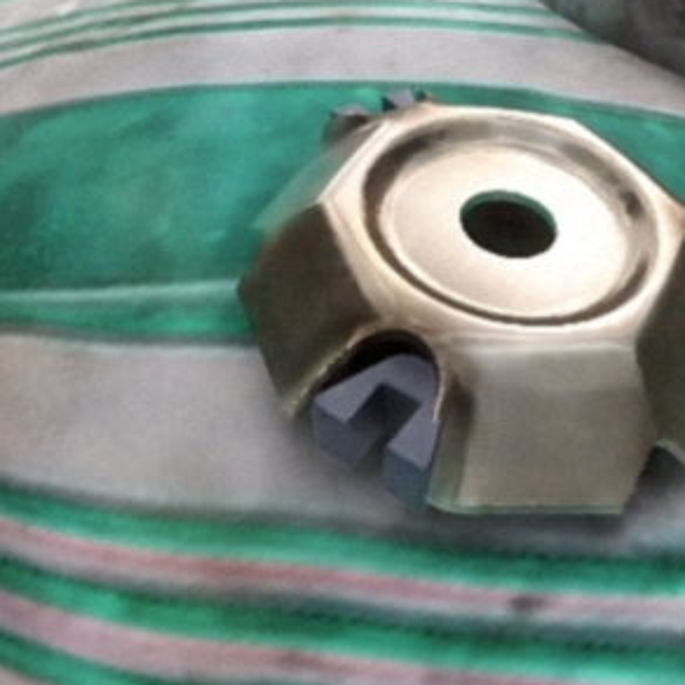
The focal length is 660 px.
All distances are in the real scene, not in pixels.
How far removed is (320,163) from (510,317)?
49mm

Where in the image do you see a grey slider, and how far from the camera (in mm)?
(402,407), 87 mm

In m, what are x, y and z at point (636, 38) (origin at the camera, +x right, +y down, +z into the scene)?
(0.082, -0.082, 0.157)

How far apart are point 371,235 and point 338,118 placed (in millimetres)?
39

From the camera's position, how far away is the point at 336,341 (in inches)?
3.56

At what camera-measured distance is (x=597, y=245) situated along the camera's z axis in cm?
9.9

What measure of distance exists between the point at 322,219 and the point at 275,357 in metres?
0.02

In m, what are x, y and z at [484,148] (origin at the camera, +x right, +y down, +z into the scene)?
(0.026, -0.034, 0.113)

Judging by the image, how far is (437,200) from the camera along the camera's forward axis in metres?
0.11

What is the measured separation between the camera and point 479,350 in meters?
0.08

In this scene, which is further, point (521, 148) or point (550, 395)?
point (521, 148)

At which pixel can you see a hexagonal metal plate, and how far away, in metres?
(618,329), 0.084 metres

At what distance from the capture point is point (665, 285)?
89mm

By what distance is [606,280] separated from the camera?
0.09m

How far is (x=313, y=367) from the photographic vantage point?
0.09m

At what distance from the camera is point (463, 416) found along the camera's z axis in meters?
0.08

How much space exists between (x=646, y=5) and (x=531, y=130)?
78 mm
